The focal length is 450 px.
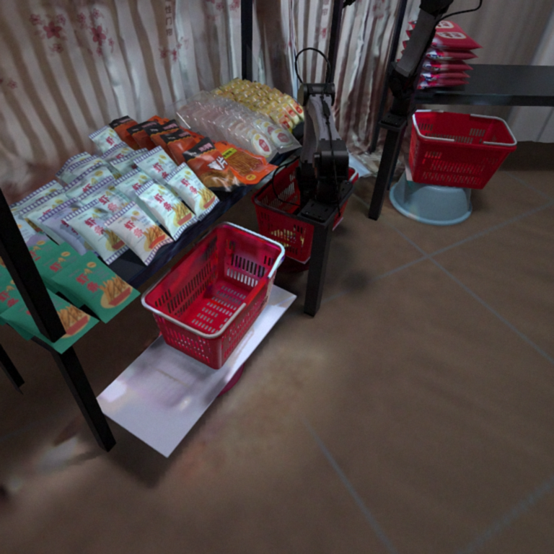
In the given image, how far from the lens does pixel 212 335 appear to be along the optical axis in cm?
104.0

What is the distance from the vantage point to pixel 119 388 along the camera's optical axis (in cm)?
115.3

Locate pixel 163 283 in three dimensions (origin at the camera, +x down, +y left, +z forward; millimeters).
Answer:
(16, 291, 1161)

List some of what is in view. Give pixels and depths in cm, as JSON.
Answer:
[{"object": "white board", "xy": [167, 376], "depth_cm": 118.9}, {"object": "red basket", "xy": [174, 326], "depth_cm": 112.7}]

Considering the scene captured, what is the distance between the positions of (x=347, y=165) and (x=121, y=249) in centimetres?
59.0

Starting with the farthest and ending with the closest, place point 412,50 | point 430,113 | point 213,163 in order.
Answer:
point 430,113
point 412,50
point 213,163

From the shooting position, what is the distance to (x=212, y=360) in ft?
3.83

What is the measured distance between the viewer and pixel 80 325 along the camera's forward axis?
34.92 inches

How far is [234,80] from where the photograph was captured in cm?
165.0

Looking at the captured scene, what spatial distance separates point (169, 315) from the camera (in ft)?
3.54

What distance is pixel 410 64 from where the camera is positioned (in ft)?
4.83

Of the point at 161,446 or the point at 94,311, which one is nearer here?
the point at 94,311

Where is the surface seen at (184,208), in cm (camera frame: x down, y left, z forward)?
(-17.0, 23.1, 113.0)

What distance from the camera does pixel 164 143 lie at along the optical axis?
4.061 feet

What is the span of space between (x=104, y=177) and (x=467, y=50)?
143.6 cm

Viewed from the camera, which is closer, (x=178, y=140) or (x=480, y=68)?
(x=178, y=140)

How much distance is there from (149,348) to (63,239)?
0.39m

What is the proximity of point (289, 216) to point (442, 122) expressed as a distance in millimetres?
924
